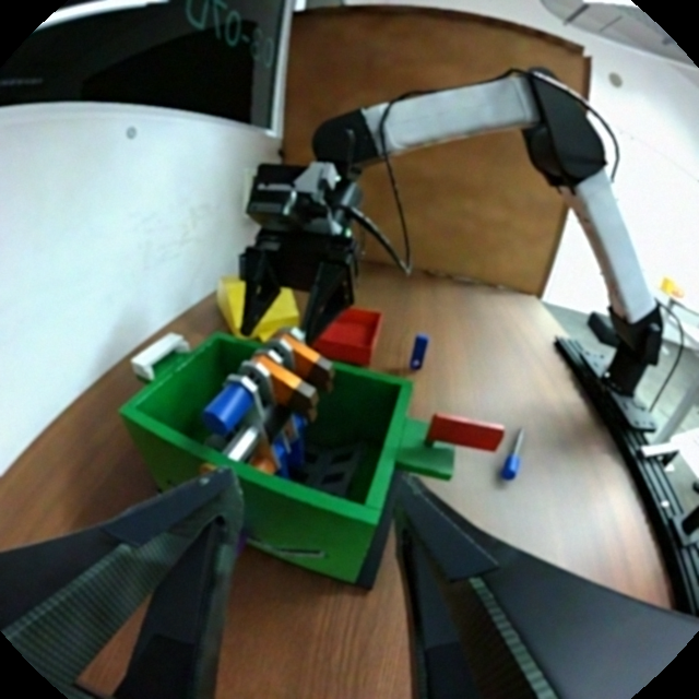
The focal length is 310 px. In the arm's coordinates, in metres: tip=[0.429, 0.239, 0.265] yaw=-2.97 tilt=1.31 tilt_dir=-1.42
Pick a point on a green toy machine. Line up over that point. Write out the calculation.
Green toy machine: pixel (272, 510)
Going straight down, the gripper lands at: (317, 607)
Gap right in the image ≈ -0.025 m
Gap up in the image ≈ 0.034 m
Image right, in the arm's axes = (cos(yaw), sin(yaw)) = (cos(-2.97), sin(-2.97)) = (-0.985, -0.171)
Image up, in the arm's axes = (-sin(yaw), cos(yaw)) = (0.171, -0.985)
Move = gap right × image right + gap up × image up = -0.025 × (-0.985, -0.171) + 0.034 × (0.171, -0.985) = (0.030, -0.029) m
Target = tip + move = (0.429, 0.239) + (0.030, -0.029) = (0.459, 0.210) m
Distance to move = √(0.030² + (-0.029)²) = 0.042 m
Lined up to begin with (within 0.02 m)? 0.042 ≥ 0.02, so no
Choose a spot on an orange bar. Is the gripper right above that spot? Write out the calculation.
Orange bar: pixel (297, 389)
Going straight down, the gripper lands at: (317, 607)
Gap right in the image ≈ -0.017 m
Gap up in the image ≈ 0.090 m
Image right, in the arm's axes = (cos(yaw), sin(yaw)) = (cos(-2.97), sin(-2.97)) = (-0.985, -0.171)
Image up, in the arm's axes = (-sin(yaw), cos(yaw)) = (0.171, -0.985)
Move = gap right × image right + gap up × image up = -0.017 × (-0.985, -0.171) + 0.090 × (0.171, -0.985) = (0.032, -0.086) m
Target = tip + move = (0.429, 0.239) + (0.032, -0.086) = (0.461, 0.153) m
Distance to move = √(0.032² + (-0.086)²) = 0.092 m
Lined up (within 0.02 m)? 0.092 ≥ 0.02, so no
